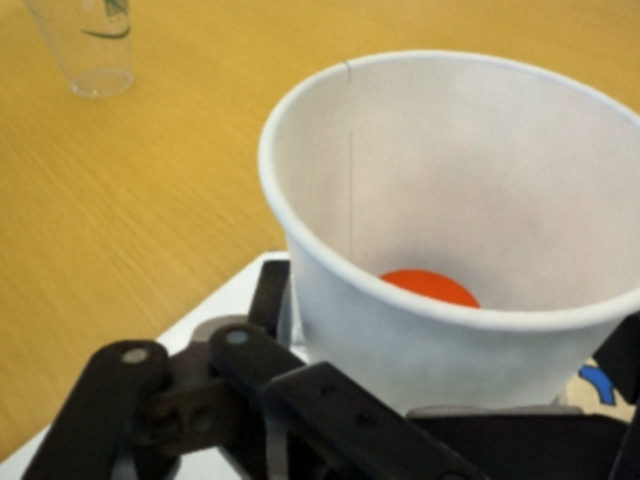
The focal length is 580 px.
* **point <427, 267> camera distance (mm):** 189
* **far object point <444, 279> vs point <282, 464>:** point <444, 279>
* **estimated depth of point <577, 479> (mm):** 82
